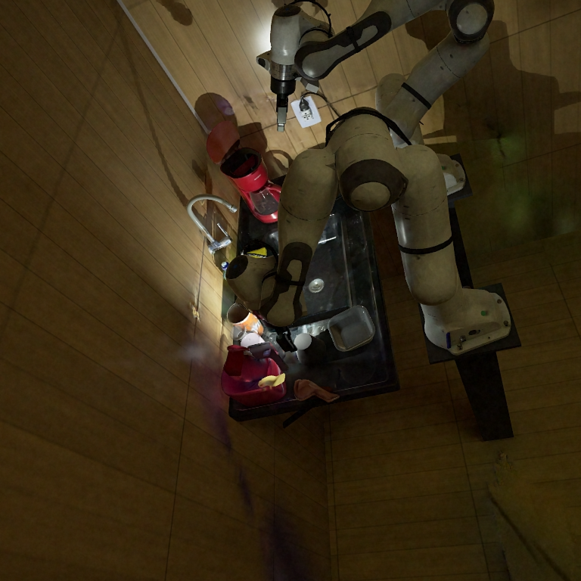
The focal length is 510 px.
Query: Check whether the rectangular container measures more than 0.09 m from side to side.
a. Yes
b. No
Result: a
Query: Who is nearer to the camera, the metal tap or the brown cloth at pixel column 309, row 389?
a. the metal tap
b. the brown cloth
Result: b
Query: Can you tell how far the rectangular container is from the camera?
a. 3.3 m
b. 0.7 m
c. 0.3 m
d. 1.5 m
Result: d
